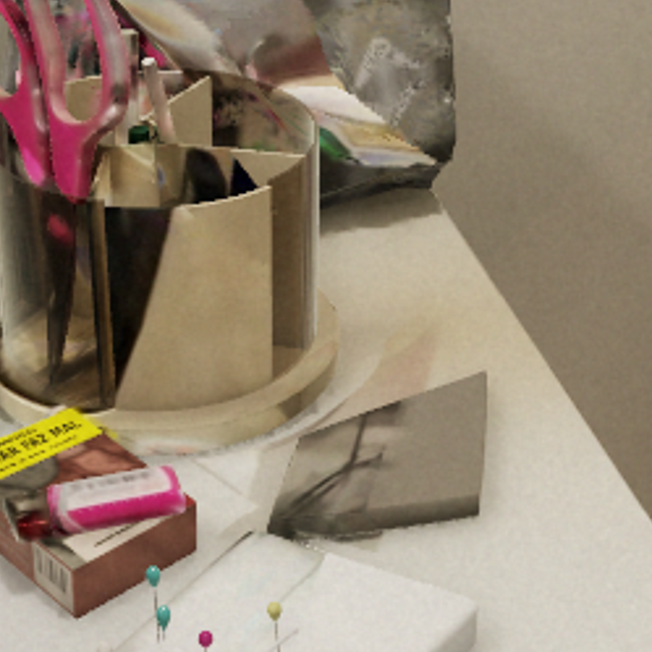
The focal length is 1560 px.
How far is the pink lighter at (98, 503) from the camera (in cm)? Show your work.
Real size ≈ 6.6 cm
Edges: (8, 521), (180, 487)
Size in pixels = √((180 − 8)² + (521 − 487)²) = 175 px
Depth = focal length × real size ÷ size in pixels = 1560 × 6.6 ÷ 175 = 58.8 cm
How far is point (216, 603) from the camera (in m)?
0.571
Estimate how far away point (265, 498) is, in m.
0.662
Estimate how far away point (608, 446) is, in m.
1.278
